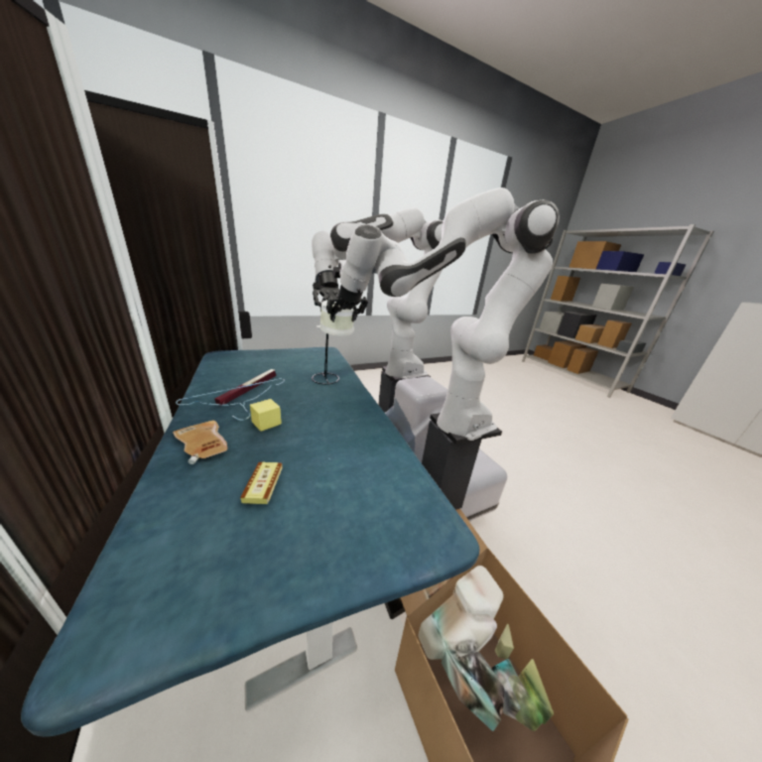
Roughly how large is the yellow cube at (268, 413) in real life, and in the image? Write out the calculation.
Real size ≈ 9.7 cm
Endpoints: (252, 418), (279, 410)
Apparent size = √((279 - 252)² + (418 - 410)²) = 28 px
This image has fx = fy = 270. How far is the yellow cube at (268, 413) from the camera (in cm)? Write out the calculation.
Depth = focal length · real size / apparent size = 270 · 9.7 / 28 = 93.5 cm
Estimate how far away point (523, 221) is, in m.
0.686
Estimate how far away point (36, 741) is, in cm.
61.1
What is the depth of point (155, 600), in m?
0.454
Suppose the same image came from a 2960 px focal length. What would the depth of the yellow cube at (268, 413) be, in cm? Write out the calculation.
Depth = focal length · real size / apparent size = 2960 · 9.7 / 28 = 1025.4 cm
